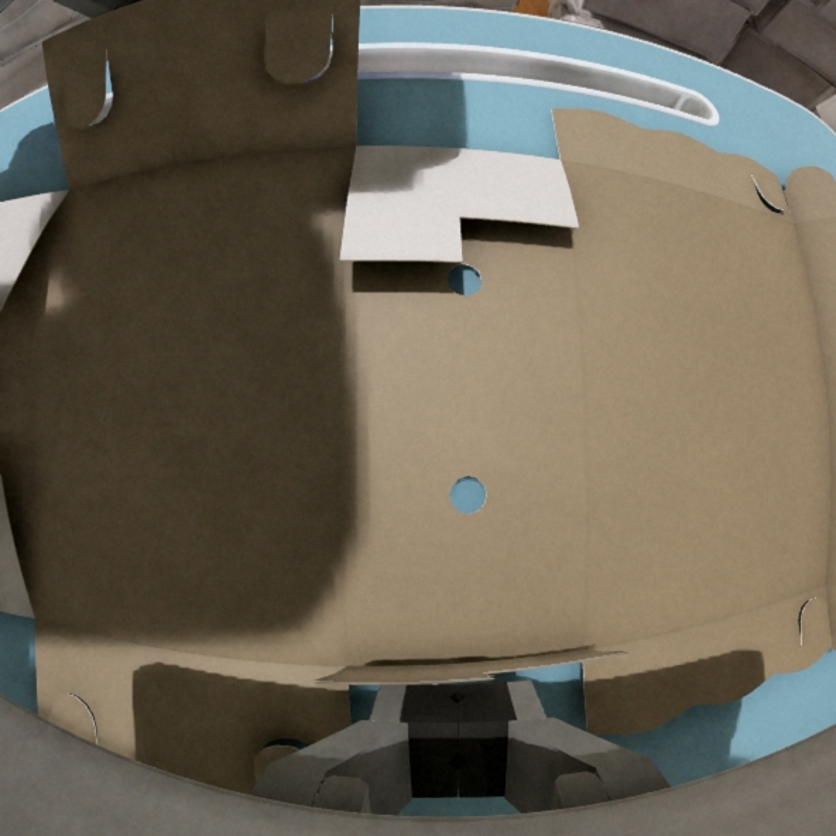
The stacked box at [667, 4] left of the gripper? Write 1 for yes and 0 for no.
0
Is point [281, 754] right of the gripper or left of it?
left
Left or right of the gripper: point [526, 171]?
right
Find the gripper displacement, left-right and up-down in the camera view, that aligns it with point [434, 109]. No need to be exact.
left by 0 inches, then up by 7 inches
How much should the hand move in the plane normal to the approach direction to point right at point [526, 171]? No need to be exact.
right by 1 inch, then up by 6 inches
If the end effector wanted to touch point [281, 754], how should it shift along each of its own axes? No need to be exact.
left by 2 inches, then down by 1 inch, then forward by 1 inch
